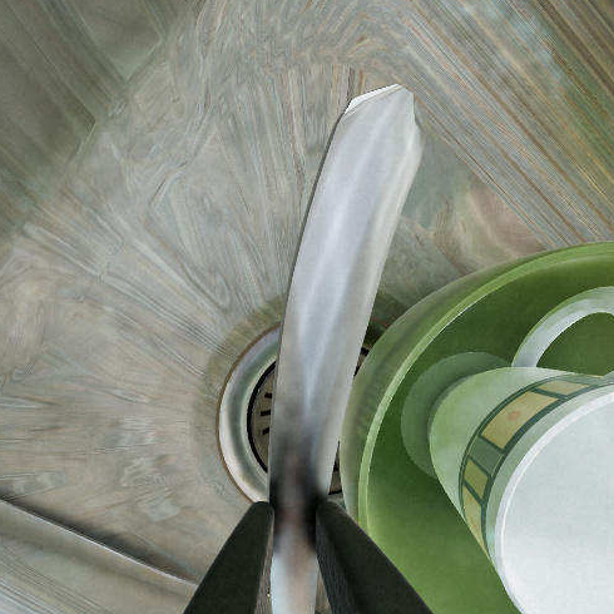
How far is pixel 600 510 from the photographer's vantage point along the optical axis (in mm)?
160

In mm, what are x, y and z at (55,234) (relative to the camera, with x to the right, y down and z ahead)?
(-104, -28, 150)

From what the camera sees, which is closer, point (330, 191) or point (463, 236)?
point (330, 191)

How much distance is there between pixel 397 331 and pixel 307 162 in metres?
0.092

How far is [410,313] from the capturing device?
14.3cm

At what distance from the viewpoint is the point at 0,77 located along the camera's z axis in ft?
0.363

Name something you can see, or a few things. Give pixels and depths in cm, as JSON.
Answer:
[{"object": "white cup", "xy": [585, 504], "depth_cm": 16.5}, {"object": "silver utensil", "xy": [19, 526], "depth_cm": 14.7}, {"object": "metal utensil", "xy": [330, 323], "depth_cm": 7.6}]

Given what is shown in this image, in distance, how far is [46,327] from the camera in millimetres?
154

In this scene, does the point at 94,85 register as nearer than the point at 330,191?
No

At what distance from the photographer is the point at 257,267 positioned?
18.0cm

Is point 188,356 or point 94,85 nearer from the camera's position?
point 94,85

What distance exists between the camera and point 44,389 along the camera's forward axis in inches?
6.08

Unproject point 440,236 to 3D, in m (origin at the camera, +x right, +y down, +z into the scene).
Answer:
(0.062, -0.032, 0.201)

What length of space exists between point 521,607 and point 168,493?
0.477 feet

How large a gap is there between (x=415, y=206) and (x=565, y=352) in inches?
3.95

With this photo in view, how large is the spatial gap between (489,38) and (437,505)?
213mm

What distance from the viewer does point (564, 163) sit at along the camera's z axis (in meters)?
0.203

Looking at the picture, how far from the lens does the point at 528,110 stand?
0.642 ft
